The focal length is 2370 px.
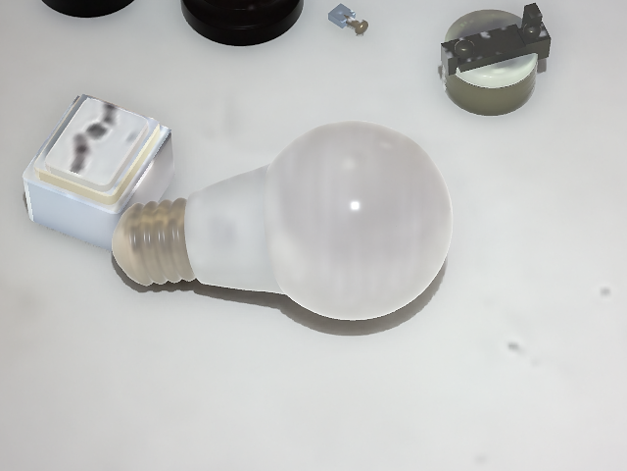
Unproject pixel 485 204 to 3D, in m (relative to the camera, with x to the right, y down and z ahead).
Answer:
(0.056, -0.010, 0.766)

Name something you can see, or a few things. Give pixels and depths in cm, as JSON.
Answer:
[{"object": "white plastic block", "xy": [130, 161], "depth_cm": 74.4}, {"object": "white light bulb", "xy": [365, 244], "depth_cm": 69.5}, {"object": "short cylinder", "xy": [480, 82], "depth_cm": 77.6}]

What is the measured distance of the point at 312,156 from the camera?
704 millimetres

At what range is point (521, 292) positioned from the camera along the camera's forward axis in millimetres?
745

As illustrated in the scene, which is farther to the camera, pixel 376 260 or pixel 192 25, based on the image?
pixel 192 25

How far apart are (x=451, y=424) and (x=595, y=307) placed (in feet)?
0.208

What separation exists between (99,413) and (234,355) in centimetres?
4.6

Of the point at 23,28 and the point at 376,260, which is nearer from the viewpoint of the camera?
the point at 376,260

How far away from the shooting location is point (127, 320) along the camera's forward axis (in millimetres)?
740

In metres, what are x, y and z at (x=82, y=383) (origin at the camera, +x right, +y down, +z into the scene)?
(-0.071, 0.045, 0.726)

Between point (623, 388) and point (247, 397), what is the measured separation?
0.377 ft

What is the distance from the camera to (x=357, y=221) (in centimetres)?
69.4

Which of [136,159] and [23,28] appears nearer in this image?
[136,159]

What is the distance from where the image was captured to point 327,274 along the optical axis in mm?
699

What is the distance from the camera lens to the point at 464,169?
77.5 centimetres

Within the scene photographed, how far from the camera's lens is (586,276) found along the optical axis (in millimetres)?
749

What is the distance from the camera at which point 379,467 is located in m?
0.707

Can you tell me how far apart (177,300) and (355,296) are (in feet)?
0.224
